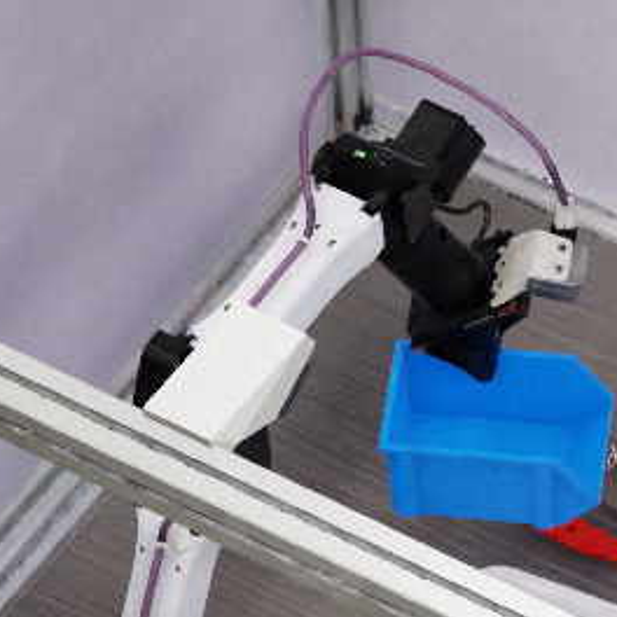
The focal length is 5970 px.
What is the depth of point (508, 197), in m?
5.102
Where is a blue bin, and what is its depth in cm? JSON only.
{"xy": [566, 480], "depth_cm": 465.4}
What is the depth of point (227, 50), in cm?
497.3
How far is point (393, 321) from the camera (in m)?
5.013
